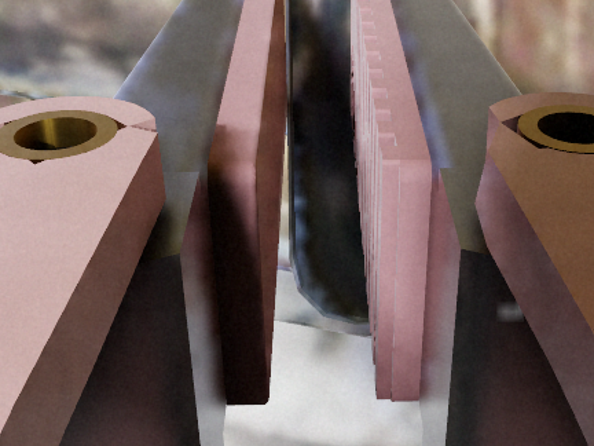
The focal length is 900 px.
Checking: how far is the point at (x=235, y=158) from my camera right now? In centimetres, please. roughly 5.6 centimetres
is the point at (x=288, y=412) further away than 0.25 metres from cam nope
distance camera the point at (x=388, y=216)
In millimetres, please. roughly 58 millimetres
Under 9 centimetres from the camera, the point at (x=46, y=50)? nope
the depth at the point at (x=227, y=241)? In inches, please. roughly 2.3 inches
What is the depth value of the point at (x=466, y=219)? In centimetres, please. roughly 4.6 centimetres
